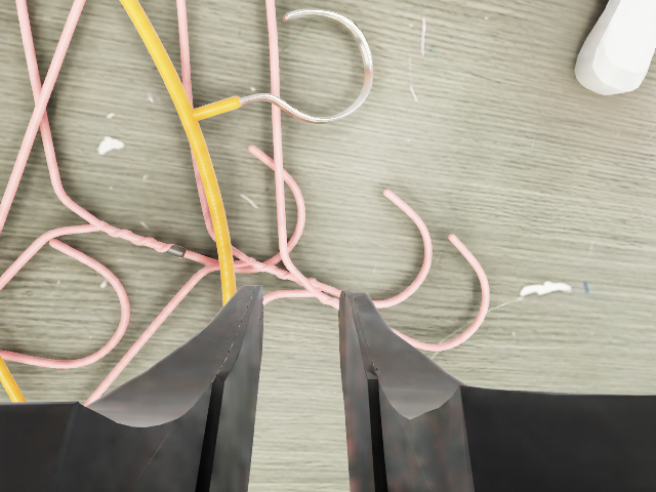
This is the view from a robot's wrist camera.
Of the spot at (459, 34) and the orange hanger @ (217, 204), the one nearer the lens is the orange hanger @ (217, 204).
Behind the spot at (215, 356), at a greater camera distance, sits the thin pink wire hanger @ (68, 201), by 12.5 centimetres.
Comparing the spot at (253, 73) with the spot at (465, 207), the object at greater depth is the spot at (465, 207).
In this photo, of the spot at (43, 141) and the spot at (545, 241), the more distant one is the spot at (545, 241).
